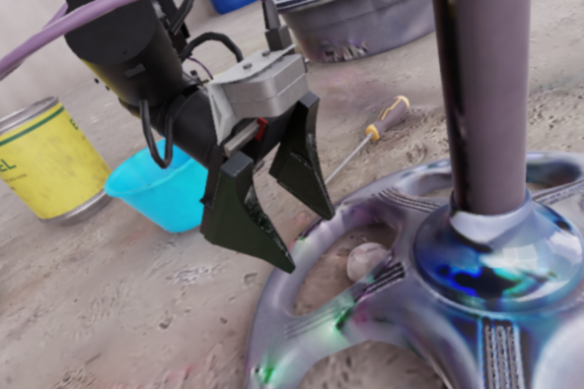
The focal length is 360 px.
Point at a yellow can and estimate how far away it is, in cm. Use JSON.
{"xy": [44, 132], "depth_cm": 62.7}
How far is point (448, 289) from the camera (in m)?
0.220
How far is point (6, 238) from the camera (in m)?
0.790
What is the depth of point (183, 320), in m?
0.405
